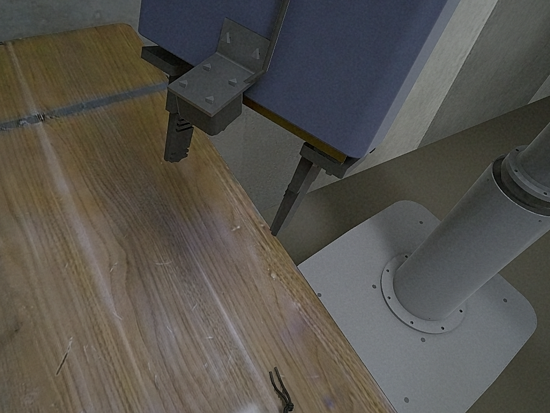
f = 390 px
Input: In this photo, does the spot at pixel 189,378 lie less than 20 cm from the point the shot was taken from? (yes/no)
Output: no
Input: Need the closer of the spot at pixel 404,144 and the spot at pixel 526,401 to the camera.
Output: the spot at pixel 526,401
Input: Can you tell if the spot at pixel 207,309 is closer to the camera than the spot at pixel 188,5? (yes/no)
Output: no
